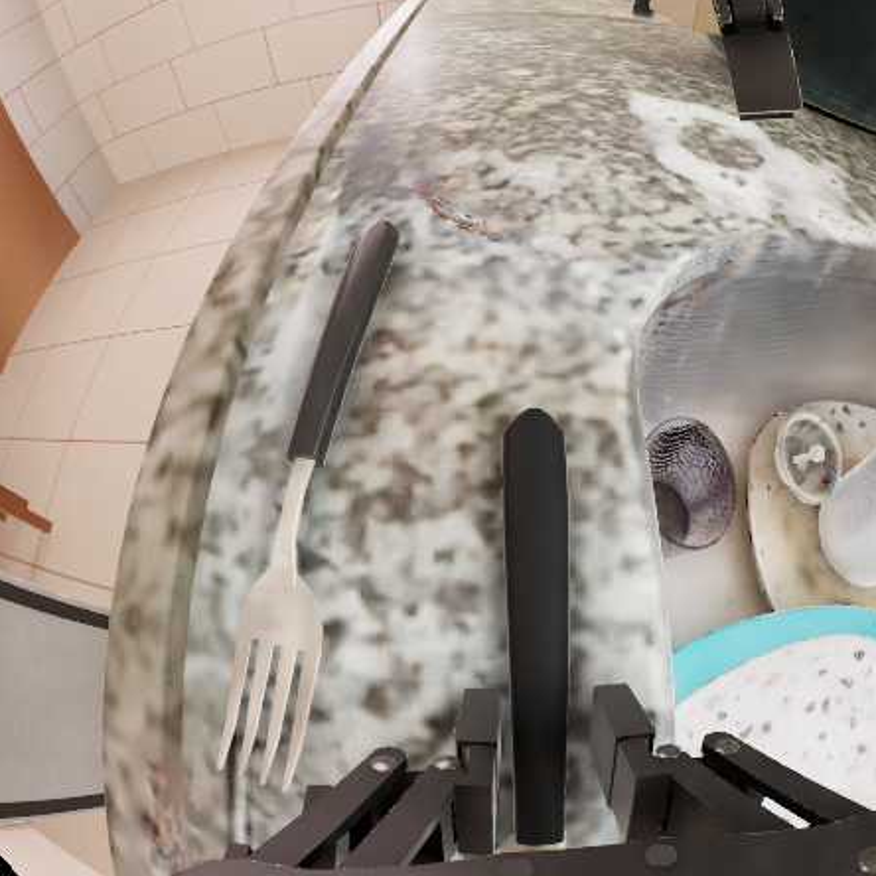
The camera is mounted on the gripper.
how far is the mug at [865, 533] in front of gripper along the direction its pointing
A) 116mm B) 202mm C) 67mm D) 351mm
A) 116mm
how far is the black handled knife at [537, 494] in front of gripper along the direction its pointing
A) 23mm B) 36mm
A) 23mm
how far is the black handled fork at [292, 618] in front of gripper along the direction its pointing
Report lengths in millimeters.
15mm
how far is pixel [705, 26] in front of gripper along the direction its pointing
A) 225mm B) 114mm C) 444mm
B) 114mm
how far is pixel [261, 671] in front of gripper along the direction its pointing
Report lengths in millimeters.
9mm
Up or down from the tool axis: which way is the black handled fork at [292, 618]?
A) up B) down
A) up
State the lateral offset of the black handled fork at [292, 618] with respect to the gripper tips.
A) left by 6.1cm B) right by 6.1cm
A) left by 6.1cm
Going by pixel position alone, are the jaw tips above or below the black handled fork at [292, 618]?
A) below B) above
A) below
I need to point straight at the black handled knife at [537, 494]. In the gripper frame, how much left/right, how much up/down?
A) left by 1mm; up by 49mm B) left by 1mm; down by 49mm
A) left by 1mm; up by 49mm
